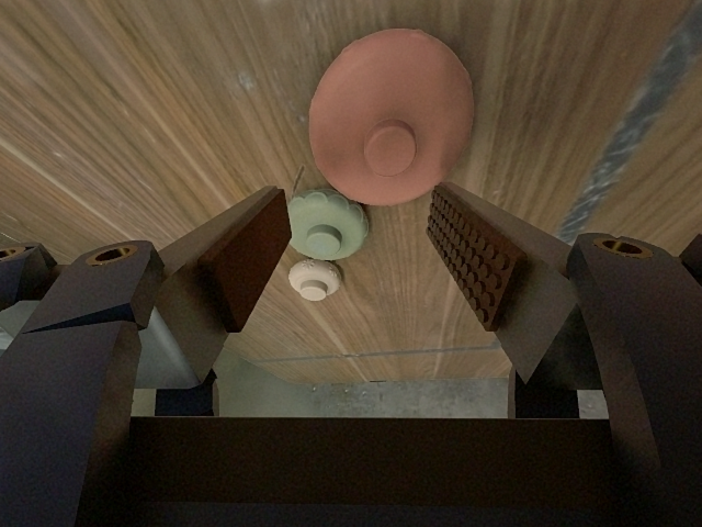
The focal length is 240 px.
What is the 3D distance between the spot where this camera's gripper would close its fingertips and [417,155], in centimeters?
5.7

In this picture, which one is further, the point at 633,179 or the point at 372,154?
the point at 633,179

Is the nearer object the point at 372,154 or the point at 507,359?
the point at 372,154

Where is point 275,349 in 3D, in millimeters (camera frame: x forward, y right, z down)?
(441, -140, 161)

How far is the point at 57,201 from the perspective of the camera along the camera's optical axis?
179 millimetres

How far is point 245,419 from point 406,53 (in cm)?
12.8

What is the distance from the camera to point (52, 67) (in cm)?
11.5

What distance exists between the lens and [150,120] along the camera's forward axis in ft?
0.437

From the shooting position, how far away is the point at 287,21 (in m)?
0.101

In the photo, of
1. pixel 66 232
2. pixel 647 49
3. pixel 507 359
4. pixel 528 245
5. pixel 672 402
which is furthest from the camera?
pixel 507 359

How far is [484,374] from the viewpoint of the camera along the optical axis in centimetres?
55.6

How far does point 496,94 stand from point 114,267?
16.3 centimetres

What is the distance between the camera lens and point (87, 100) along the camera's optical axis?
126 millimetres

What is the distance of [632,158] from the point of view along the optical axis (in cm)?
14.5

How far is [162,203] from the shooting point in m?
0.179

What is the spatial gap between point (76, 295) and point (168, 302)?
1.1 cm

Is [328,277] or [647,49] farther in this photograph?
[328,277]

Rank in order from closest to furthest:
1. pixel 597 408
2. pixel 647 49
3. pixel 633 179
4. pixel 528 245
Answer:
pixel 528 245 < pixel 647 49 < pixel 633 179 < pixel 597 408

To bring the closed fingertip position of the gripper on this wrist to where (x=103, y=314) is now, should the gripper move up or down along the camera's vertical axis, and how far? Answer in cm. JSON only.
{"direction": "down", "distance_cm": 2.8}

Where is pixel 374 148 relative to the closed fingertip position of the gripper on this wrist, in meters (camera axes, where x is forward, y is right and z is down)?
(0.019, 0.009, -0.034)

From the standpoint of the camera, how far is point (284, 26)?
103 millimetres

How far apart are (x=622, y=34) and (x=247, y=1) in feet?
0.527

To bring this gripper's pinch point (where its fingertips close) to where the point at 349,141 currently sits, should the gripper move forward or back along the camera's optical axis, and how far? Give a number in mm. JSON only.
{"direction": "forward", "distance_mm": 25}

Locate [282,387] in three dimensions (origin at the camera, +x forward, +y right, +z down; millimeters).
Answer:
(689, -200, 360)

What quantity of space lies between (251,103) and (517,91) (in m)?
0.137

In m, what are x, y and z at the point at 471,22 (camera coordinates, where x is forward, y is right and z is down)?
(0.101, 0.051, -0.102)

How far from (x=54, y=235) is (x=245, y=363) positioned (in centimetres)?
65.5
